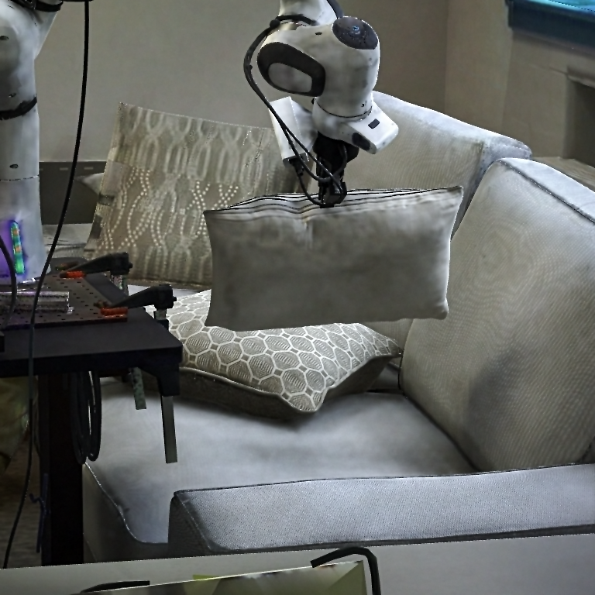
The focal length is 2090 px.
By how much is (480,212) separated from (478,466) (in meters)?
0.562

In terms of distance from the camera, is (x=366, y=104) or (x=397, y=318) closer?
(x=366, y=104)

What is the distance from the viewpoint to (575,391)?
10.431 ft

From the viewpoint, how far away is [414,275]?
3371mm

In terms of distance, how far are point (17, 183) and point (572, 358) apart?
2.966 ft

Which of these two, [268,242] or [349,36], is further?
[268,242]

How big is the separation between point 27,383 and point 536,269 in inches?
54.90

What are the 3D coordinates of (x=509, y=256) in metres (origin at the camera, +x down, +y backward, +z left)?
(-0.070, -3.592, -0.365)

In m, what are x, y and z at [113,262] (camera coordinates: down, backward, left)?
(-0.053, -3.155, 0.278)

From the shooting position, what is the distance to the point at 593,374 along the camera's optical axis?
3.158 m

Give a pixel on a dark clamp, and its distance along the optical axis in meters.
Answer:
(164,383), 2.967 meters

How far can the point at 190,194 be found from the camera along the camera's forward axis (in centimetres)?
464.0

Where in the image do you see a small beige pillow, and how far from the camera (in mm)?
(264, 235), 3283 mm

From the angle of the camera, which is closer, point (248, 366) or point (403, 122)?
point (248, 366)

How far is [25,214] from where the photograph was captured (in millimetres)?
2939

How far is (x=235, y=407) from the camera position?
12.016 feet

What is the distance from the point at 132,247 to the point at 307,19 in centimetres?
159.9

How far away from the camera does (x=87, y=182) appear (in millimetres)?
4961

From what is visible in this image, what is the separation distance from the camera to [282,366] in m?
3.616
